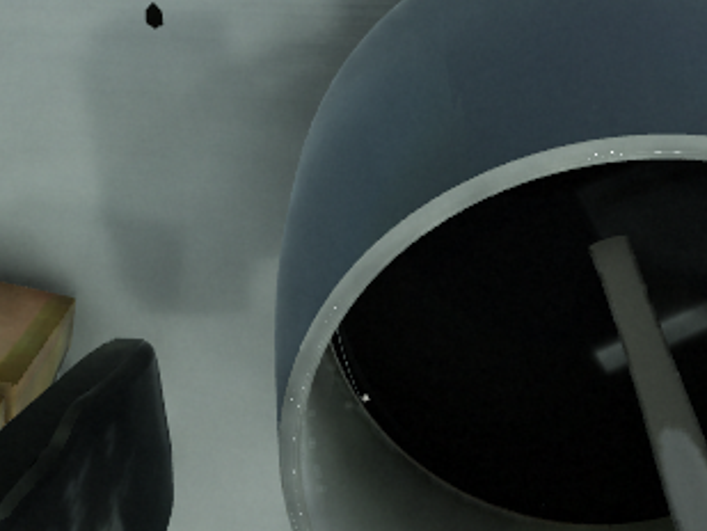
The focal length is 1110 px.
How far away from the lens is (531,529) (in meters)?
0.171

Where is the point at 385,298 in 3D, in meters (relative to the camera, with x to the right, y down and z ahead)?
(0.005, 0.005, 0.159)

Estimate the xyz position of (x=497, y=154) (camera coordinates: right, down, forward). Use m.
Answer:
(0.014, -0.011, 0.105)

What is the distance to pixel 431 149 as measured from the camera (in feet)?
0.370

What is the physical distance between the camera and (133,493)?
0.127m

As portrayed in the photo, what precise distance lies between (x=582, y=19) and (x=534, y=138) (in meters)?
0.024

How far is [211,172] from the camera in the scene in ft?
0.672

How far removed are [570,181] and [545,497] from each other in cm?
5.4

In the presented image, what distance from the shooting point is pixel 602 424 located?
0.543ft

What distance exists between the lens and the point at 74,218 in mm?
213

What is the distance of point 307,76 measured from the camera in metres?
0.194

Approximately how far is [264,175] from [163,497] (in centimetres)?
8.1

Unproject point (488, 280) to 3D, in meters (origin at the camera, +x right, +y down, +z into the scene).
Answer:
(0.019, 0.002, 0.156)

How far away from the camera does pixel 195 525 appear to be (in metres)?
0.244

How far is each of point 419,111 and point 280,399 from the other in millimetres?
34

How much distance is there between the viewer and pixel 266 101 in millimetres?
197
